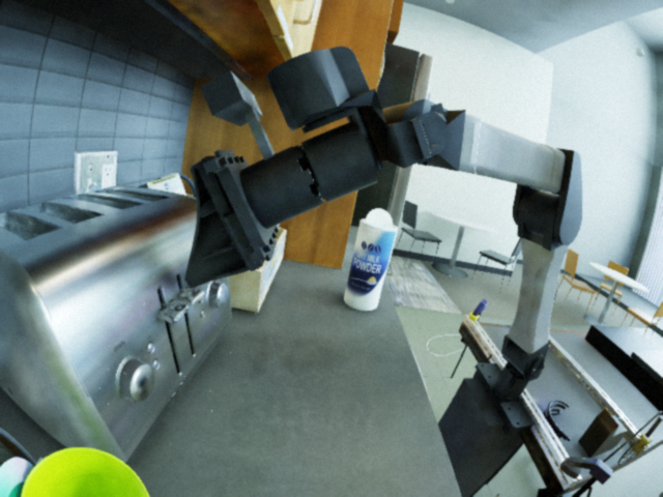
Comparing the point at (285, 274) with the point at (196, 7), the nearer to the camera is the point at (196, 7).
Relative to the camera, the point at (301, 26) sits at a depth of 0.451 metres.
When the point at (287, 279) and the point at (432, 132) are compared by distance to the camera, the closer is the point at (432, 132).
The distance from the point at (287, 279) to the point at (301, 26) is 0.553 metres.
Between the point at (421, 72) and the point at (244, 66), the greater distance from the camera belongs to the point at (421, 72).
